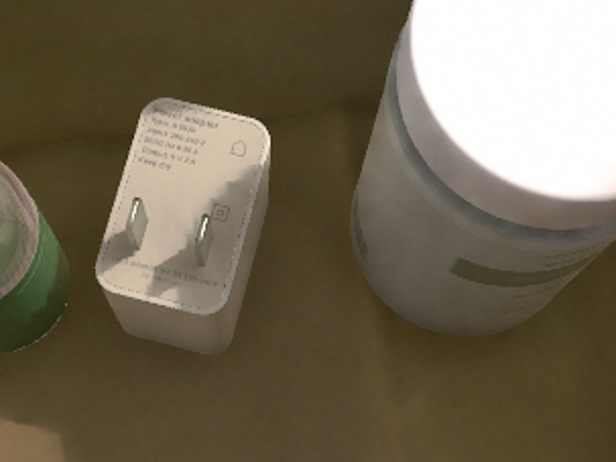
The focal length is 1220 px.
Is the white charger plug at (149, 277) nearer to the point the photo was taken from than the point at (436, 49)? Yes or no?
No.
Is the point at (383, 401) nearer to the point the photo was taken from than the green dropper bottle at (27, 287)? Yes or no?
No.
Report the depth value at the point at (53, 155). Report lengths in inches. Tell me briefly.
The camera sees the point at (53, 155) at a depth of 11.0 in.
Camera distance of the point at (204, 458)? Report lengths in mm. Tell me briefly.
The range from the camera to the point at (204, 458) is 261 mm.
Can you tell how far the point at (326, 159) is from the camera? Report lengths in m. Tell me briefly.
The depth of the point at (326, 159) is 0.281 m.
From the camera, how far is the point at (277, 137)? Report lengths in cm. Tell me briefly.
The camera is separated from the point at (277, 137) by 28.2 cm.
